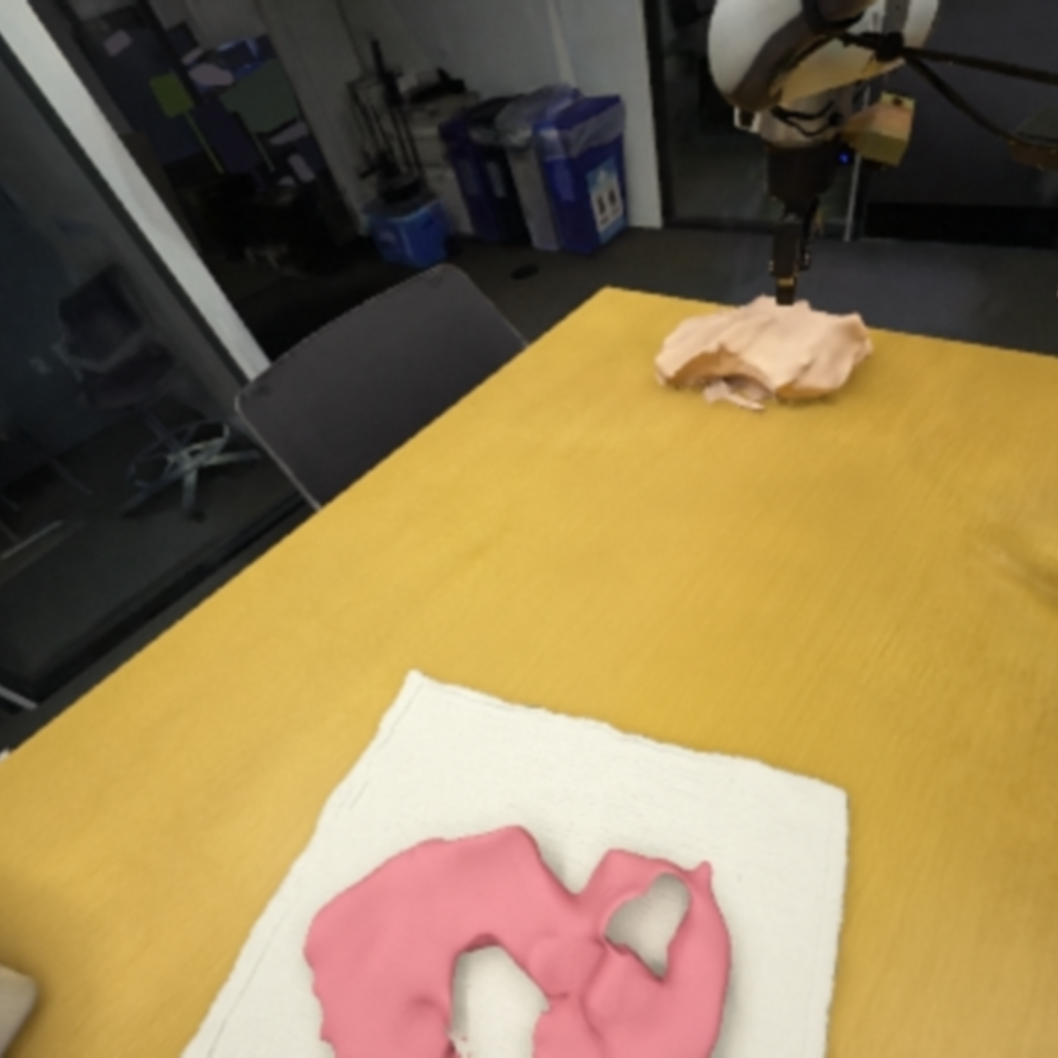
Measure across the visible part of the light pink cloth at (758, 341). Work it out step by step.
Physical size ≈ 13.4 cm
Edge pixels: (749, 305), (774, 399)
Size in the image = sqrt((774 - 749)^2 + (399 - 305)^2) = 97 px
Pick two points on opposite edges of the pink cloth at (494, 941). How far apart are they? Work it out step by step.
Physical size ≈ 31.2 cm
Edge pixels: (305, 941), (731, 941)
Size in the image = 731 - 305 = 426 px
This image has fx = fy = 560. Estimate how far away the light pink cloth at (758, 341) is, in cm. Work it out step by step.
Distance = focal length * physical size / size in the image = 560 * 13.4 / 97 = 77.4 cm
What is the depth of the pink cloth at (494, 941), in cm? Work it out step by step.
Distance = focal length * physical size / size in the image = 560 * 31.2 / 426 = 41.0 cm
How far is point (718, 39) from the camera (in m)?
0.453
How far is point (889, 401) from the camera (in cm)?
73.7
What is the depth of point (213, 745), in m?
0.585
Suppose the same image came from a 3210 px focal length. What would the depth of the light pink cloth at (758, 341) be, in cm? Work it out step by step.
Distance = focal length * physical size / size in the image = 3210 * 13.4 / 97 = 443.4 cm
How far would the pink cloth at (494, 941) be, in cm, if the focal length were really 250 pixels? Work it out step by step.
Distance = focal length * physical size / size in the image = 250 * 31.2 / 426 = 18.3 cm
